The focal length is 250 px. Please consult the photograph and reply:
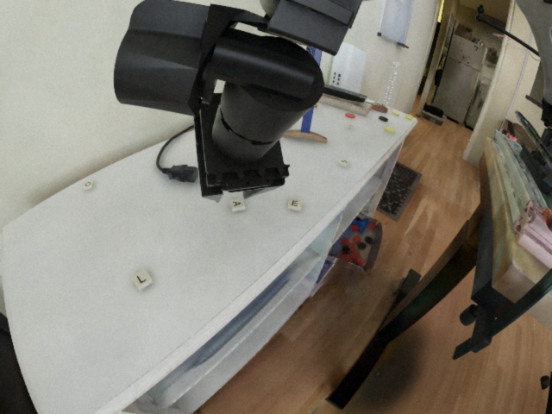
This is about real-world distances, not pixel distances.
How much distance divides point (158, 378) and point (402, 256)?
1.181 metres

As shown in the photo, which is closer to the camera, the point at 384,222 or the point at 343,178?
the point at 343,178

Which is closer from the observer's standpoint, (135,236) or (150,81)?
(150,81)

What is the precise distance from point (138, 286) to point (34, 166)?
1.252 ft

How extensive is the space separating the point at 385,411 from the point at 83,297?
88.5 cm

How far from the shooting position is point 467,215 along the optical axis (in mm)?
1408

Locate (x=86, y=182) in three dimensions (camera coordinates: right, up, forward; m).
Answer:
(-0.323, 0.042, 0.330)

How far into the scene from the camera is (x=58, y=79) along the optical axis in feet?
0.904

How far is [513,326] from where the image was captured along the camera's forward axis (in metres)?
0.730

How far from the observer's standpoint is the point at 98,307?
0.192 meters

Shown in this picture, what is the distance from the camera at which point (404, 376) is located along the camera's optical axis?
2.111ft

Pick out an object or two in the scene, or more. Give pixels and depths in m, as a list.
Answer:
- black power cable [185,175]: 0.351 m
- clear water bottle [386,99]: 0.789 m

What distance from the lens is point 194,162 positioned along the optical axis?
1.330ft

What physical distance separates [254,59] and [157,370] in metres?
0.247

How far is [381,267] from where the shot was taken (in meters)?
1.028

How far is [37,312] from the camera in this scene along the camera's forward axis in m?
0.162

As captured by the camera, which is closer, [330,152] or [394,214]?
[330,152]

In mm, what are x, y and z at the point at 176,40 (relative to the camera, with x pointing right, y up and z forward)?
(-53, 88, 101)
